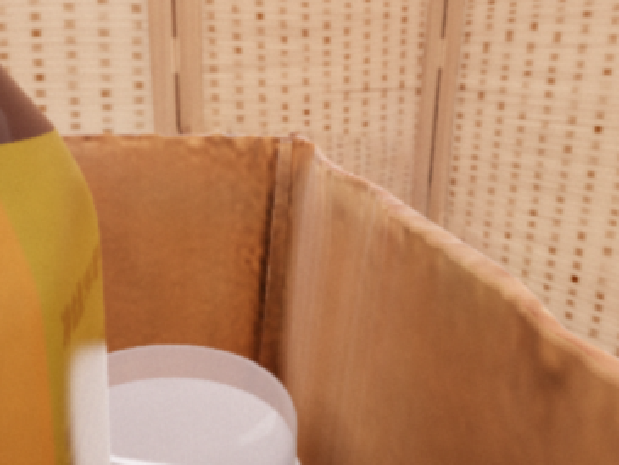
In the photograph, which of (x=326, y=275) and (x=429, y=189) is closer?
(x=326, y=275)

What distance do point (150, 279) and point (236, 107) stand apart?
26.93 inches

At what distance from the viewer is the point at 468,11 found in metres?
1.081

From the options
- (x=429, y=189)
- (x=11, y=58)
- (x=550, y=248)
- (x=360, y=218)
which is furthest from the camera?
(x=429, y=189)

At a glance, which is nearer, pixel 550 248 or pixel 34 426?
pixel 34 426

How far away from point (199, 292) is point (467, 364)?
0.176 m

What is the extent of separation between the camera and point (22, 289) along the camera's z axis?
5.7 cm

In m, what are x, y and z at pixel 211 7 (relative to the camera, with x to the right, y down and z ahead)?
(-0.130, -0.295, 0.863)

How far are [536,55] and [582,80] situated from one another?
83 mm

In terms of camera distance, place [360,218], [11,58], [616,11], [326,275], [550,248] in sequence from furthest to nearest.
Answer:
[550,248]
[616,11]
[11,58]
[326,275]
[360,218]

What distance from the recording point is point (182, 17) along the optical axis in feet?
2.775

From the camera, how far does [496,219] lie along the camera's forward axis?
3.565 feet

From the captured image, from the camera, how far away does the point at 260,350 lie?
0.907 feet

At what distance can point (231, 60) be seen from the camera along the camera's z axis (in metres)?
0.899

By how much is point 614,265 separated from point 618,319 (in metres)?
0.073

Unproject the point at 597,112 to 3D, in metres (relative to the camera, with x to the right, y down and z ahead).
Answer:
(0.370, -0.155, 0.924)

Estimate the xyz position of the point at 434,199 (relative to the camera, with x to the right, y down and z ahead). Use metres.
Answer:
(0.210, -0.056, 1.172)

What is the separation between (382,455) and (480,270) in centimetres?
5.6

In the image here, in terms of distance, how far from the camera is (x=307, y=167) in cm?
24.0

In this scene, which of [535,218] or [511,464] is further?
[535,218]

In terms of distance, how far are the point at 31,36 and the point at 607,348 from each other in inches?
34.29

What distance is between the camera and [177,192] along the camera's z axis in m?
0.260

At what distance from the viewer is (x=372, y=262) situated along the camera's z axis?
6.13 inches
